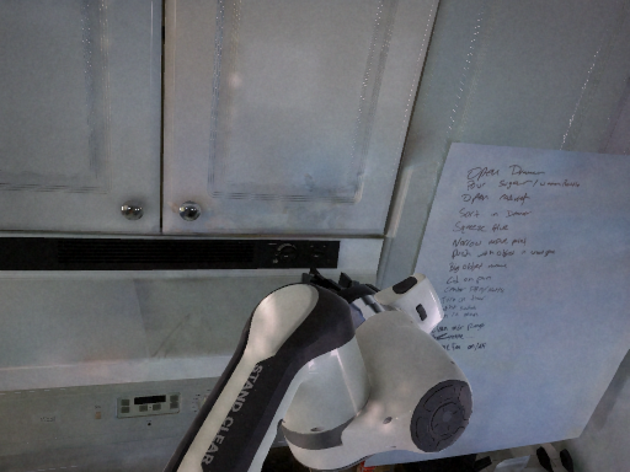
Point [81, 223] is at a depth of 70 cm.
From the lens, point [220, 91] is about 67 cm away.
Of point [361, 231] and point [351, 380], the one with the larger depth is point [361, 231].
